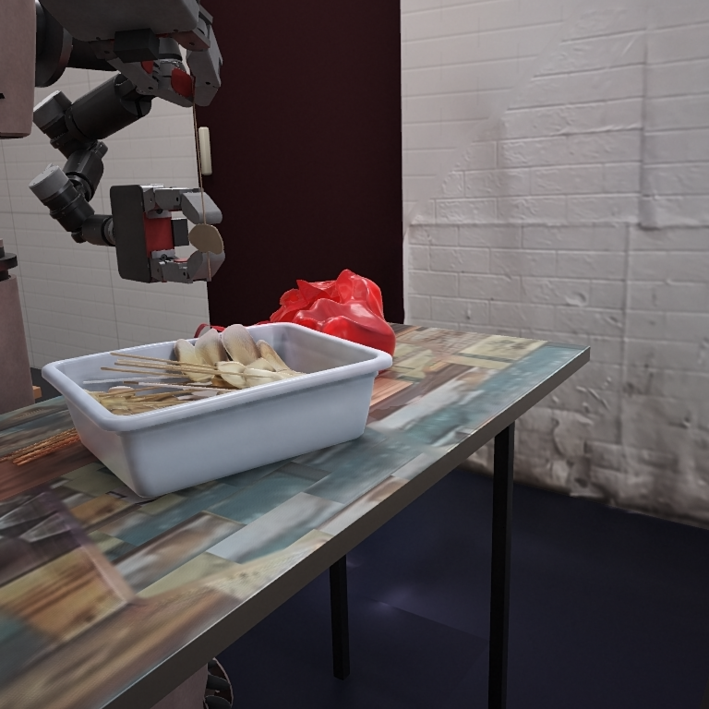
i need the depth for the food slice near (209, 236)
(in feet) Roughly is fine. Answer in JSON. Answer: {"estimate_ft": 3}
How far away from the viewer does the surface at (633, 47) sit? (in feet) Roughly is fine. Answer in JSON. Answer: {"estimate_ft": 6}
Does the filled skewer near (261, 377) appear closer to the camera than the surface at (608, 233) in this picture? Answer in JSON. Answer: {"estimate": true}
What depth would a depth sensor at the camera report for the surface at (623, 78)? (in feet) Roughly is fine. Answer in JSON. Answer: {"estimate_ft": 6}
the surface at (545, 7) further than 10 ft from cam
Answer in JSON. Answer: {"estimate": false}
Looking at this photo, what's the depth of the surface at (22, 342)? (in feet) Roughly is fine. Answer in JSON. Answer: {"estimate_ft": 3}
Estimate how far from the lens the surface at (490, 342) is. (in feet) Roughly is fine. Answer in JSON. Answer: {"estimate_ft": 4}
